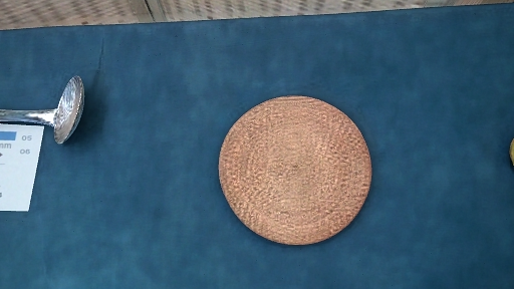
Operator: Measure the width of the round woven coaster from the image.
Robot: Looks like 6.1 inches.
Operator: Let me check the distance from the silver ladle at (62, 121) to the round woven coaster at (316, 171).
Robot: About 10.9 inches apart.
